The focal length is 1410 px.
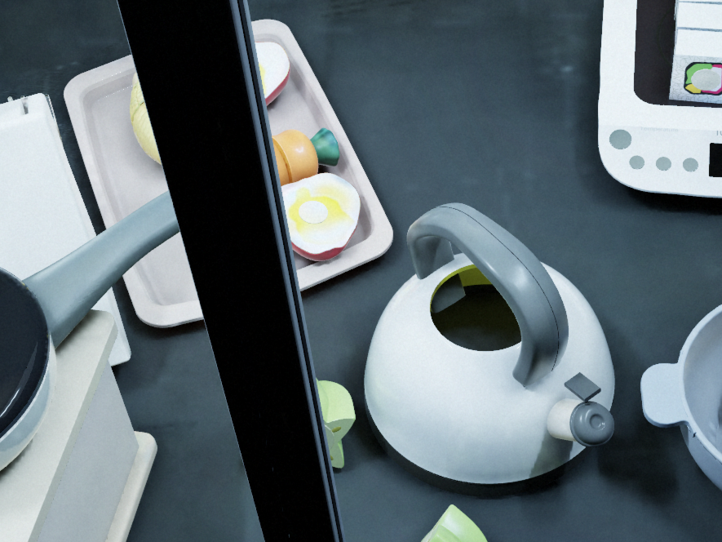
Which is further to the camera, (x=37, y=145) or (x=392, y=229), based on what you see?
(x=392, y=229)

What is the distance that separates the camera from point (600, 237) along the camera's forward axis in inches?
30.66

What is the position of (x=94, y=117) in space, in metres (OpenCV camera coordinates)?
(-0.164, -0.094, 0.868)

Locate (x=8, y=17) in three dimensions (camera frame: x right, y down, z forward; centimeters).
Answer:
(-23.6, -16.9, 94.2)

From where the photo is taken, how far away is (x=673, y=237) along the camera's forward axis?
77.5cm

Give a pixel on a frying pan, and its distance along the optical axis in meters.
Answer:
(73, 295), 0.603 meters

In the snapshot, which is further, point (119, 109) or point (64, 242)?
point (119, 109)

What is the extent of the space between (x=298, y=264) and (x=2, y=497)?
0.252 metres

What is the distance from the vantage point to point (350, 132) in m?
0.847

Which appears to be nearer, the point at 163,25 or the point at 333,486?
the point at 163,25

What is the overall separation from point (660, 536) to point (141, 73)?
471mm

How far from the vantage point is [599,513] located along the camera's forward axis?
26.43 inches

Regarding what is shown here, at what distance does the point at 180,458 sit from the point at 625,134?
0.302m

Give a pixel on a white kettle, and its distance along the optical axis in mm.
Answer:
[471,330], 742 mm

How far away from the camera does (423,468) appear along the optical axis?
68.2 cm

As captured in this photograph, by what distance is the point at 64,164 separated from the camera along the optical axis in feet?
2.285

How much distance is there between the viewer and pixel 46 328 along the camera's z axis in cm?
58.5

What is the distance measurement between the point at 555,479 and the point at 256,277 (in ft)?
1.345

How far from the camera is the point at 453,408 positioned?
25.71 inches
